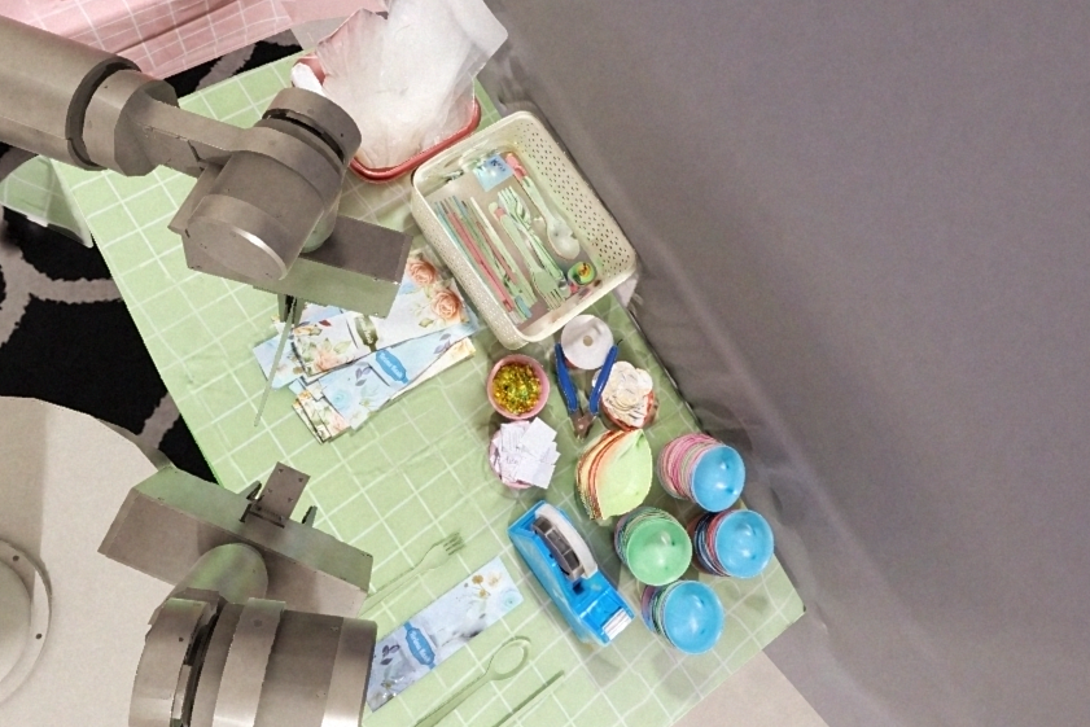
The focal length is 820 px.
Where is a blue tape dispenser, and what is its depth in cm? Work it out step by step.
Pixel: (555, 551)
Endpoints: (527, 510), (614, 637)
Span in pixels = √((614 − 527)² + (637 − 510)²) = 154 px
Actual span ≈ 17.2 cm
Depth = focal length × actual span / span in pixels = 820 × 17.2 / 154 = 91.6 cm
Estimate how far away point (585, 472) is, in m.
1.006
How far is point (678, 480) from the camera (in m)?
1.014
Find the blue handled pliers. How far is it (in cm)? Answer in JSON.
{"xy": [572, 401], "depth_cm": 106.0}
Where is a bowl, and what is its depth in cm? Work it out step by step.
Pixel: (700, 623)
Endpoints: (662, 618), (724, 618)
Span in pixels = 724 − 662 = 62 px
Actual span ≈ 7.2 cm
Depth = focal length × actual span / span in pixels = 820 × 7.2 / 62 = 95.2 cm
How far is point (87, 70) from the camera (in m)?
0.464
